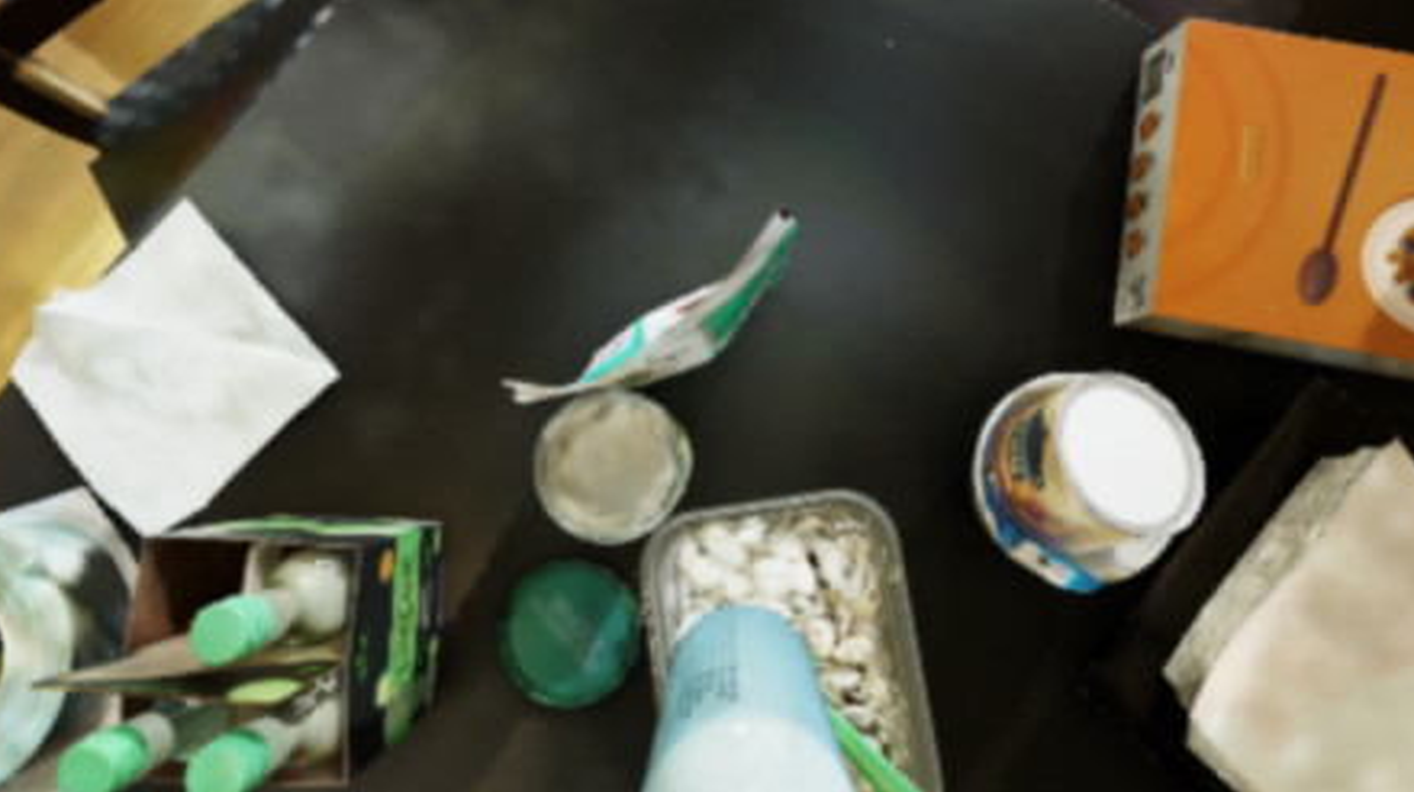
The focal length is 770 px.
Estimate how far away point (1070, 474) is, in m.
0.39
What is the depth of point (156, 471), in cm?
49.9
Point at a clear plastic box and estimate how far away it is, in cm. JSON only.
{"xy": [919, 742], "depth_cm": 40.8}
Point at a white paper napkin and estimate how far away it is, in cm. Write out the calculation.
Location: (181, 317)
Edge pixels: (66, 453), (260, 283)
Size in the image = √((260 − 66)² + (453 − 283)²) = 258 px
Actual size ≈ 16.2 cm
Distance = focal length × actual size ÷ size in the image = 770 × 16.2 ÷ 258 = 48.3 cm
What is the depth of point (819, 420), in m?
0.50
